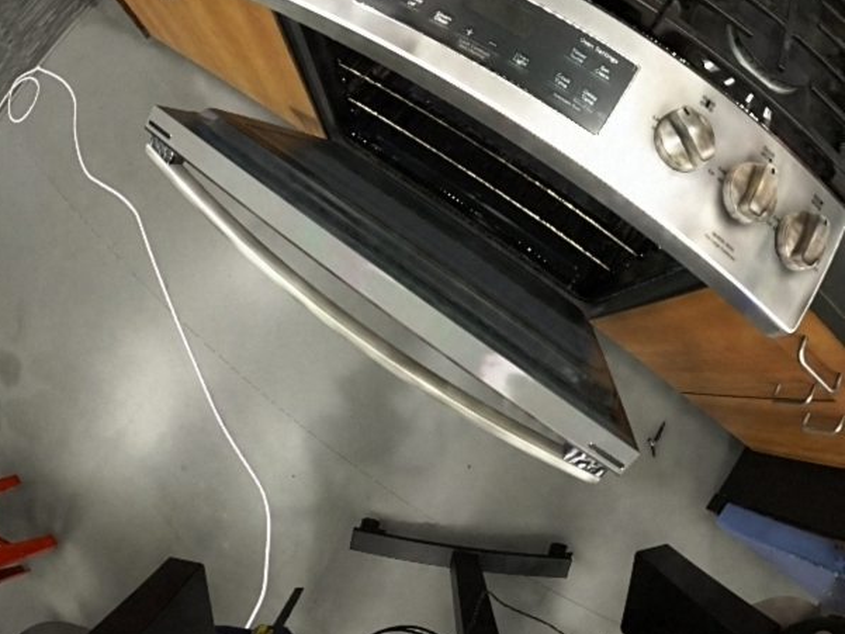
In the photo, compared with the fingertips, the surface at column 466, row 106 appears higher.
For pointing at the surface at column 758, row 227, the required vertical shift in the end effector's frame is up.
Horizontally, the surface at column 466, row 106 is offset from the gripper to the right.
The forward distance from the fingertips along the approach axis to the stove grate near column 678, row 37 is 193 mm.
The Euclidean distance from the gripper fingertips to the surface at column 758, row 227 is 387 mm.
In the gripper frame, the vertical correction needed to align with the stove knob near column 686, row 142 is 184 mm up.
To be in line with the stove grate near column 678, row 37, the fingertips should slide 234 mm right.
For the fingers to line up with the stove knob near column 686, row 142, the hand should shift 215 mm right.
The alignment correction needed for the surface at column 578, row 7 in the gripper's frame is 152 mm right and 317 mm up.
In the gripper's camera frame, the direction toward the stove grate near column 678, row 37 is up.
